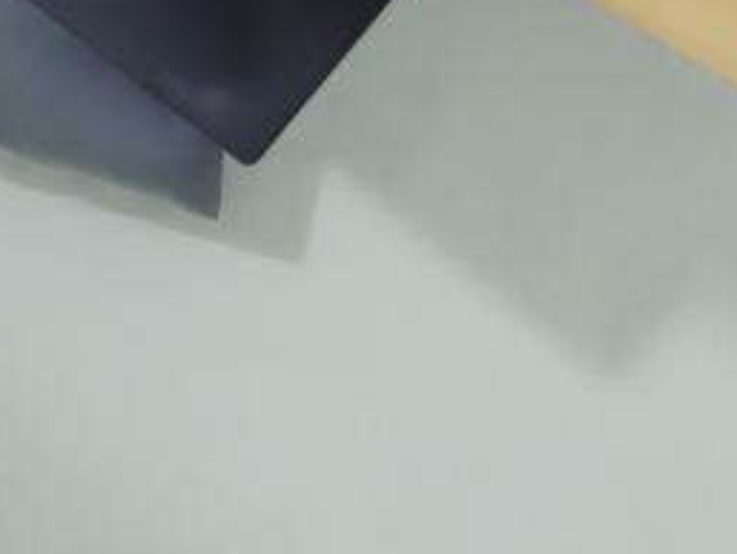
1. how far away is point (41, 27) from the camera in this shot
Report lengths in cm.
50.7
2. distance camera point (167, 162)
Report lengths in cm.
52.6
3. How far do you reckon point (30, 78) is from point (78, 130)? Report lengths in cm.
1.5
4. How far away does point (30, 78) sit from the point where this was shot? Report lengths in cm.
51.1
